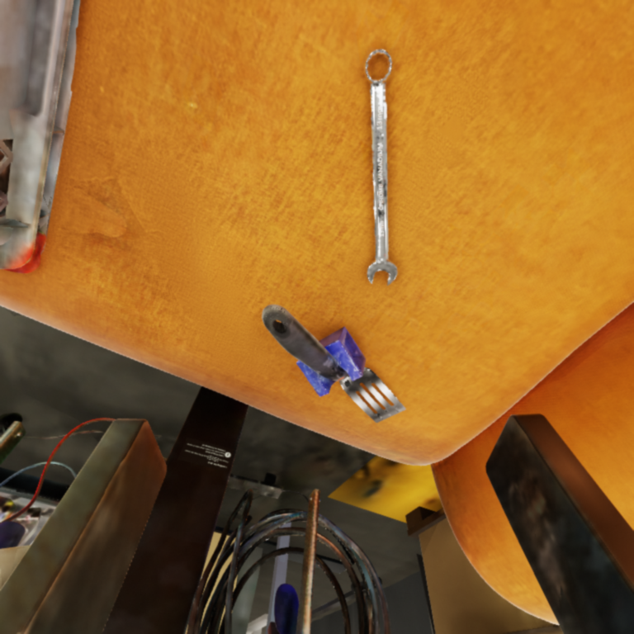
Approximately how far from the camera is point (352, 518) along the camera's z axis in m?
1.467

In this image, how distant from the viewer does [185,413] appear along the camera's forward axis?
3.582ft

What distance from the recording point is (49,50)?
0.657 feet

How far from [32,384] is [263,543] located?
4.196 feet

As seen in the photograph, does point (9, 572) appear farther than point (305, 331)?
No

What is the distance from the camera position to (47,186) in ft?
0.848

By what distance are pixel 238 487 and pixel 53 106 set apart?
1295mm

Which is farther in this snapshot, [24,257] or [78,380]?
[78,380]

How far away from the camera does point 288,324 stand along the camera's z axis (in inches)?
10.00

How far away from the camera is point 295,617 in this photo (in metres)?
0.290

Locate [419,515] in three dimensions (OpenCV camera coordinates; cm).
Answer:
(43.5, 84.0, 134.4)

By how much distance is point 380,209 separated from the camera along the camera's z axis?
10.17 inches

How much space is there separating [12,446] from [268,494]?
1.125m

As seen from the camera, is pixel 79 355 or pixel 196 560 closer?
pixel 196 560

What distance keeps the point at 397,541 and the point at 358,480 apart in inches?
23.28

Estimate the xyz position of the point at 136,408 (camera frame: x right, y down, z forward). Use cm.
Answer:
(-61.6, 31.1, 108.4)

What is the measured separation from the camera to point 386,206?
0.258 metres
